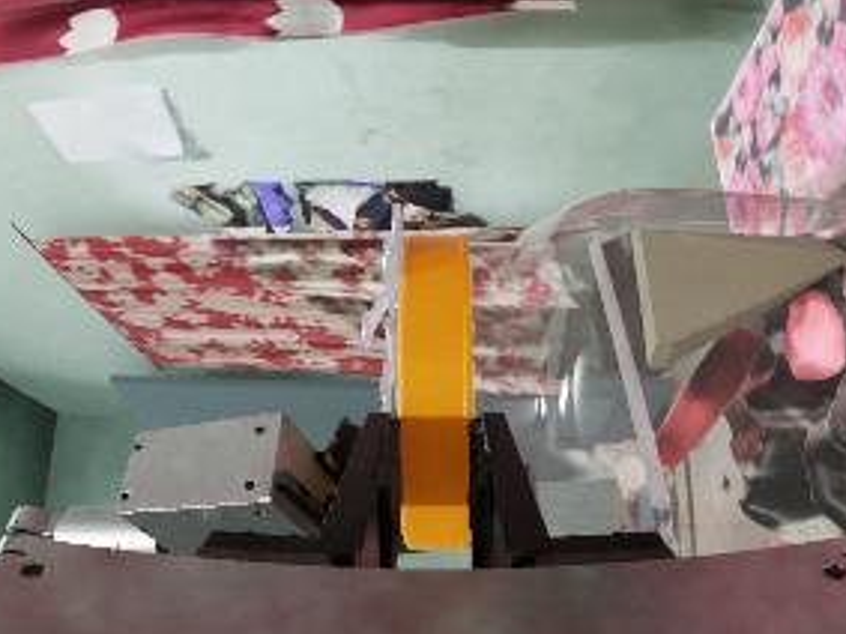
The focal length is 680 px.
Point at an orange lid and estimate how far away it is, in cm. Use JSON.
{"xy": [428, 465], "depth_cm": 18.7}
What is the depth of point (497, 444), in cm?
16.4
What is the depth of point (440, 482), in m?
0.189
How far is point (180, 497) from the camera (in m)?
0.266
